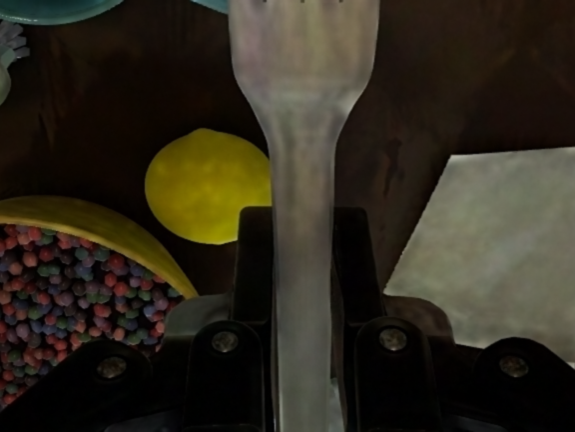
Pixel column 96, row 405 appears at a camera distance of 0.13 metres.
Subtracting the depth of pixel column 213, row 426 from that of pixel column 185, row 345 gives 0.03 metres.
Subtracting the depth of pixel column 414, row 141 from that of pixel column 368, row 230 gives -0.20 metres.
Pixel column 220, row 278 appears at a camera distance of 0.41 metres.
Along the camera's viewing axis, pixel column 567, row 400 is 0.13 metres out.
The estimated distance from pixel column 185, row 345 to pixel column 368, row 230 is 0.04 metres.
